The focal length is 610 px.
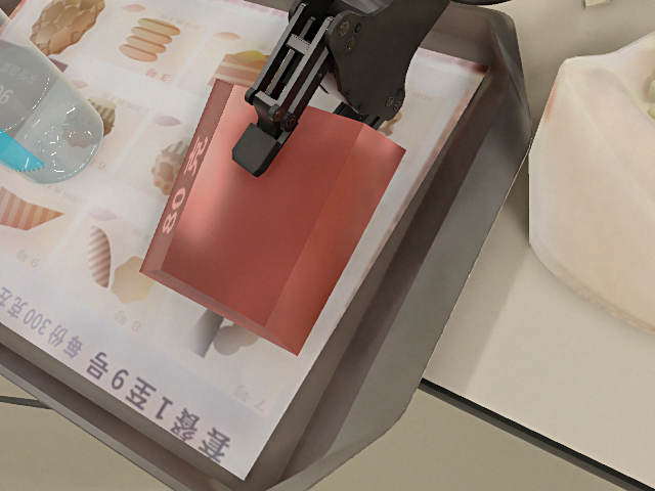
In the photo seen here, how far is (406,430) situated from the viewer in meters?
0.57

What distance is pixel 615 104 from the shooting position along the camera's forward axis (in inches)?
10.12

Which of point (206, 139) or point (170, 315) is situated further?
point (170, 315)

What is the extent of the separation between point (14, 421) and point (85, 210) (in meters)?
0.45

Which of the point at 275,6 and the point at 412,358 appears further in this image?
the point at 275,6

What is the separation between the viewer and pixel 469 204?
0.29 meters

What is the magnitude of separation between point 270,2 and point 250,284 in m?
0.23

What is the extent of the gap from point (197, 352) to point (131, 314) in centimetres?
4.7

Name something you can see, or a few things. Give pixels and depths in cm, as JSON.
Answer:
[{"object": "red box", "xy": [312, 218], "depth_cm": 26.1}, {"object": "tray", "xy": [339, 404], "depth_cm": 27.8}]

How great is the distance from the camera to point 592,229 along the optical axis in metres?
0.27

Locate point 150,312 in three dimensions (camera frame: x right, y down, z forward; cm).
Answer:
(-9.6, 3.7, 33.1)

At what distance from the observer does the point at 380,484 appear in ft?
1.85

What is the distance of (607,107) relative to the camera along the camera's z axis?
0.26 meters

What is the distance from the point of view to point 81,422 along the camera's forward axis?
29.8cm

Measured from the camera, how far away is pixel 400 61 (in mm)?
297

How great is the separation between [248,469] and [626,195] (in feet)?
0.68

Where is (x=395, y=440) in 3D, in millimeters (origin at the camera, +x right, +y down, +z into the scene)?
(64, 183, 572)

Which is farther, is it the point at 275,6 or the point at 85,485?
the point at 85,485
